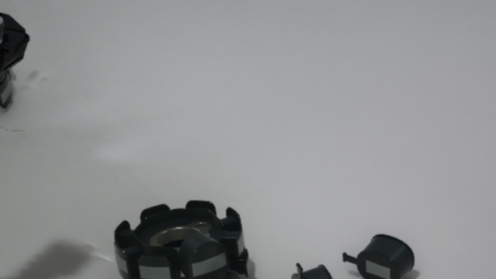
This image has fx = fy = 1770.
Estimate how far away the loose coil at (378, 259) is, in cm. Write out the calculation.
Physical size ~ 3.5 cm
Opposite edges: (363, 277), (396, 238)
Size in the image = sqrt((396 - 363)**2 + (277 - 238)**2) = 51 px
Depth = focal length * physical size / size in the image = 1770 * 3.5 / 51 = 121.5 cm
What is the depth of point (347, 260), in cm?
118.2
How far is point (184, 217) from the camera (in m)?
1.184
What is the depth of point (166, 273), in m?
1.123
